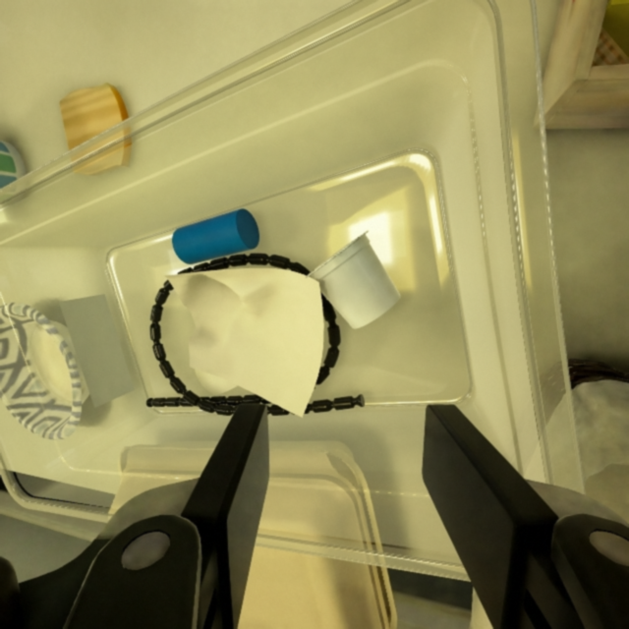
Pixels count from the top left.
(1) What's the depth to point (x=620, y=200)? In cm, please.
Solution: 17.2
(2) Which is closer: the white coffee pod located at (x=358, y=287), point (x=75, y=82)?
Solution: white coffee pod located at (x=358, y=287)
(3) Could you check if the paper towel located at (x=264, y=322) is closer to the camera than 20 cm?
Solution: No.
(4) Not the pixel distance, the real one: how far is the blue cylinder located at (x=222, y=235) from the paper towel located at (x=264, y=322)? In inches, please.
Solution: 2.8
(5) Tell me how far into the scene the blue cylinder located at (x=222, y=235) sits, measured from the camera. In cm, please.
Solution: 22.7
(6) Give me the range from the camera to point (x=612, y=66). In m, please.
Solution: 0.117
